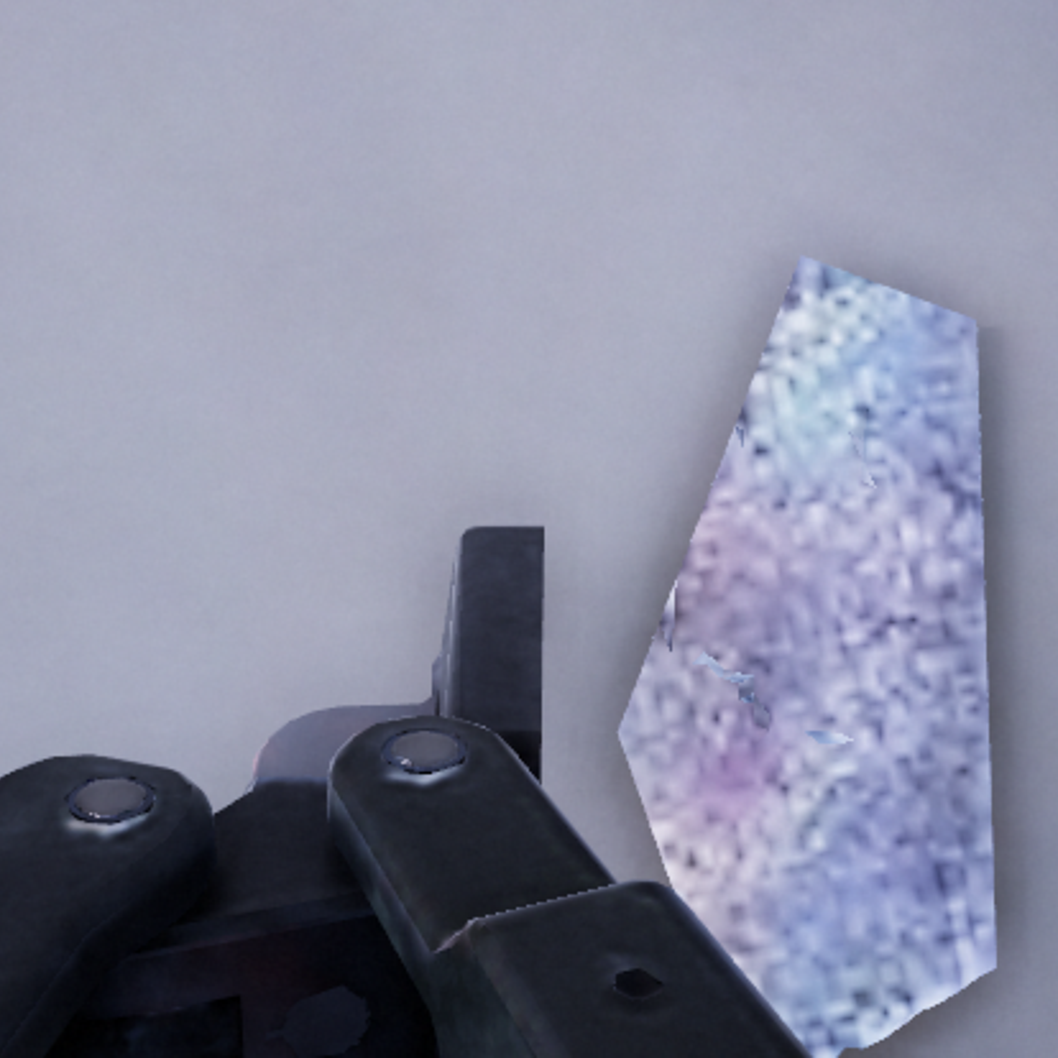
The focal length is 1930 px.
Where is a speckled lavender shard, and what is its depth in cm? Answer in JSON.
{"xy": [747, 752], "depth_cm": 17.1}
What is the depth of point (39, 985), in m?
0.10
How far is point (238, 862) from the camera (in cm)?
11.6
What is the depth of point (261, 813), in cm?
12.2
